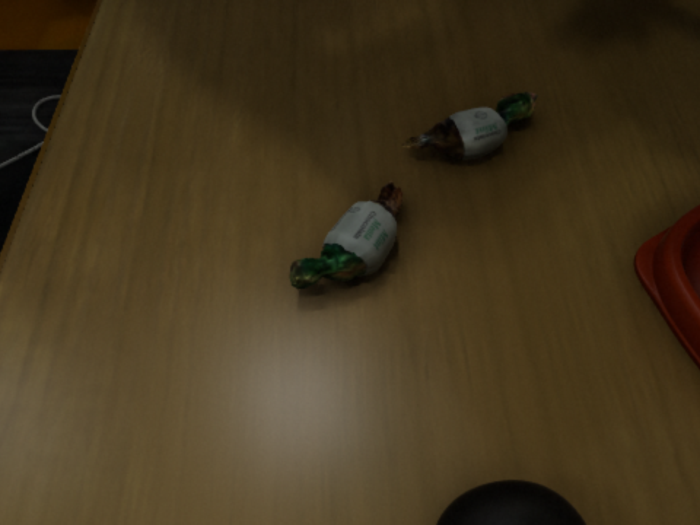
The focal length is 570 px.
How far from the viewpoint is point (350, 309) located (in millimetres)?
196

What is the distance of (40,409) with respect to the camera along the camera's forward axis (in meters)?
0.179

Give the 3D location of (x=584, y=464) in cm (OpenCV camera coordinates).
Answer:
(6.9, 5.9, 16.4)

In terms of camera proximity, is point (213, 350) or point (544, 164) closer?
point (213, 350)

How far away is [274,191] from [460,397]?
0.350 ft

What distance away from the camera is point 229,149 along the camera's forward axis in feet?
0.787

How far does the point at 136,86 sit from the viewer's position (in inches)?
10.37

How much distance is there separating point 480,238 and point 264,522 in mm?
120

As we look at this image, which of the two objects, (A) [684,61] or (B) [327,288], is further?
(A) [684,61]

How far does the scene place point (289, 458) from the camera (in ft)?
0.552

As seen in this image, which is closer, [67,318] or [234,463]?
[234,463]

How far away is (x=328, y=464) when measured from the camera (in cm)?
16.7

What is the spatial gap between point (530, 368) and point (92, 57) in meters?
0.241

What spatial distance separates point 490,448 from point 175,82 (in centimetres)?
20.7

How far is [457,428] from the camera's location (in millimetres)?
172

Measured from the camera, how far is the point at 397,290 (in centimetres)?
19.9

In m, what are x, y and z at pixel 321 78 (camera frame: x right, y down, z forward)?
(-0.013, -0.085, 0.265)
